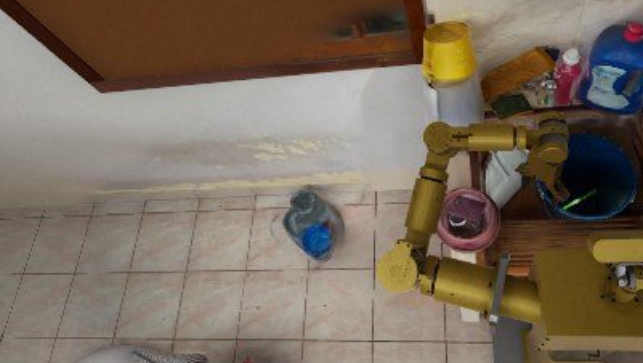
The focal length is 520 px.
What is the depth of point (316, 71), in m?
1.769
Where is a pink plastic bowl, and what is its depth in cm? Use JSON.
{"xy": [494, 216], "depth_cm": 153.8}
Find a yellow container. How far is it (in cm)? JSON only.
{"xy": [448, 48], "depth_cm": 143.8}
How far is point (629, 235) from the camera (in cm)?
92.0
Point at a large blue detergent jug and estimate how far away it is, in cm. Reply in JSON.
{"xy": [600, 85], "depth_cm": 156.7}
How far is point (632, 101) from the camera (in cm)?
158.4
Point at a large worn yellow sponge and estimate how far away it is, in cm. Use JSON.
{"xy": [539, 58], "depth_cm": 156.3}
